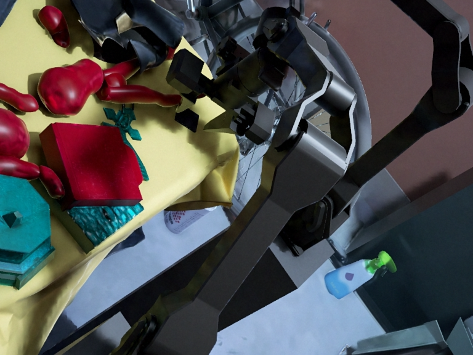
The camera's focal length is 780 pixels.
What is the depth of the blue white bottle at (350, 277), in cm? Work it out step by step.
Physical size ≈ 7.9 cm
Endpoints: (344, 266), (357, 287)
Apparent size = √((357 - 344)² + (287 - 266)²) = 25 px
Distance from the camera = focal length · physical size / apparent size = 780 · 7.9 / 25 = 246.5 cm
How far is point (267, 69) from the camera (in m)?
1.061
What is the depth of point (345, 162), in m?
0.850
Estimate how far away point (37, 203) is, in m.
0.930
